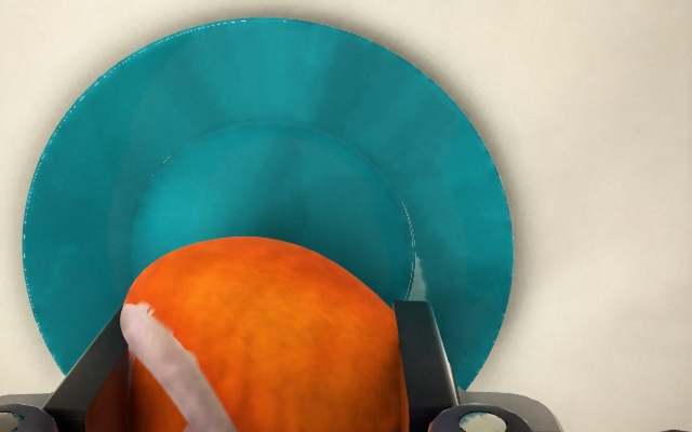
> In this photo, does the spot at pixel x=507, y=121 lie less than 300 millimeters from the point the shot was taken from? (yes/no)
Yes.
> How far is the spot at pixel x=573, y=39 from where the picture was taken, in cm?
Around 14.7 centimeters.
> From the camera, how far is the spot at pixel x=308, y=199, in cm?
Around 15.2 centimeters.
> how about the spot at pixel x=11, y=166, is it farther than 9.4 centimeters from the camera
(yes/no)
Yes.
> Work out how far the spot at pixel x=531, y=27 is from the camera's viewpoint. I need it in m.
Around 0.146 meters.
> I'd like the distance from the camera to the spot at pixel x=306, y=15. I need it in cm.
Around 14.5 centimeters.
